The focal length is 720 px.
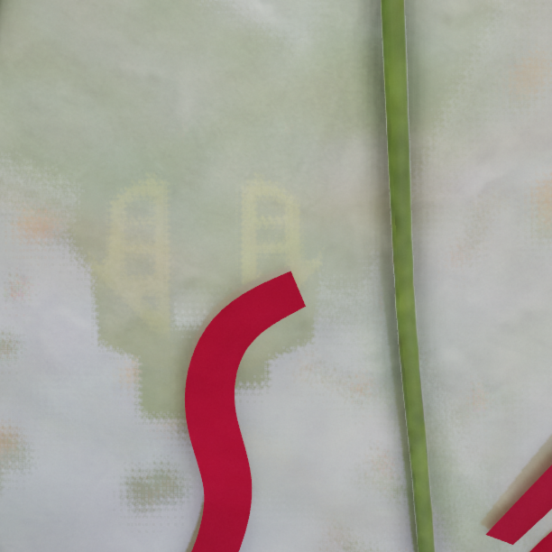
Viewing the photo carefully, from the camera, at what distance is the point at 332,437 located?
179 mm

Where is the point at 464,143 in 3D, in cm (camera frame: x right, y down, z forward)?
(4.0, -2.8, 15.5)

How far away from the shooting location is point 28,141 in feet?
0.483

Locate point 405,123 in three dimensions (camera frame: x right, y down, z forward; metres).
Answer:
(0.025, -0.030, 0.140)

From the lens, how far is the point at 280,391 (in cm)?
17.3

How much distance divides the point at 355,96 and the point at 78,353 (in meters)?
0.085

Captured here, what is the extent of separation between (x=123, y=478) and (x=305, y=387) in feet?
0.165

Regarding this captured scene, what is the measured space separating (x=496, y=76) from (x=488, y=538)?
11.5 centimetres

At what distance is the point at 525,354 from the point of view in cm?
17.5

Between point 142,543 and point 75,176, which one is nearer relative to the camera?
point 75,176

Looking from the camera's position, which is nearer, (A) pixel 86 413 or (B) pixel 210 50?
(B) pixel 210 50

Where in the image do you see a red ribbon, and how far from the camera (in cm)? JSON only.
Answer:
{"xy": [213, 394], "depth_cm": 17.0}

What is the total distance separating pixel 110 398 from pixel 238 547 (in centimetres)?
5.2

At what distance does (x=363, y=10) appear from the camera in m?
0.144

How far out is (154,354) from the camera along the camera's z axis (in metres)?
0.167

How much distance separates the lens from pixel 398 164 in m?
0.143

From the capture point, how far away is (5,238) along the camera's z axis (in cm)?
15.4
